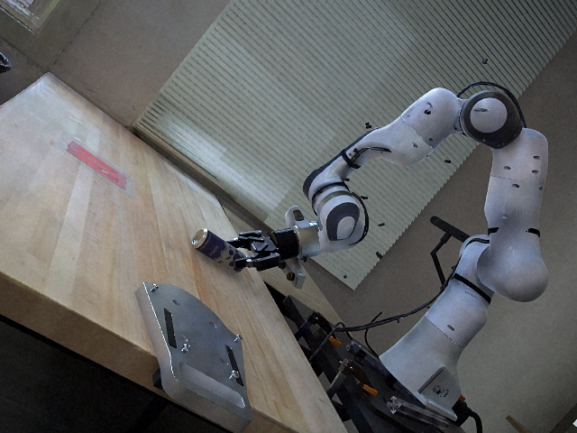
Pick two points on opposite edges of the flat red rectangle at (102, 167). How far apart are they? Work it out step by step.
Physical span ≈ 20.6 cm
Edge pixels: (58, 138), (135, 189)
Span in the image = sqrt((135 - 58)^2 + (189 - 138)^2) = 92 px
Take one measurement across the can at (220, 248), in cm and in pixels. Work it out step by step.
Physical span ≈ 5.1 cm
Edge pixels: (213, 260), (225, 241)
Span in the image = sqrt((225 - 213)^2 + (260 - 241)^2) = 22 px
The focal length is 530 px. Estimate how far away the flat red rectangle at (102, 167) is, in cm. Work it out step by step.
Depth = focal length * physical span / span in the image = 530 * 20.6 / 92 = 118.7 cm
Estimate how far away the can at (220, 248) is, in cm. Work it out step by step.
Depth = focal length * physical span / span in the image = 530 * 5.1 / 22 = 122.9 cm
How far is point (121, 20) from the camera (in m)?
1.880
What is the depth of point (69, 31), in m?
1.837
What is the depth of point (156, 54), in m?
1.948
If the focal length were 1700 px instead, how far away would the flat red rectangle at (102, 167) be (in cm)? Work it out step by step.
Depth = focal length * physical span / span in the image = 1700 * 20.6 / 92 = 380.7 cm
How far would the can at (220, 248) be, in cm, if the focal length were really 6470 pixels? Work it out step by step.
Depth = focal length * physical span / span in the image = 6470 * 5.1 / 22 = 1499.9 cm
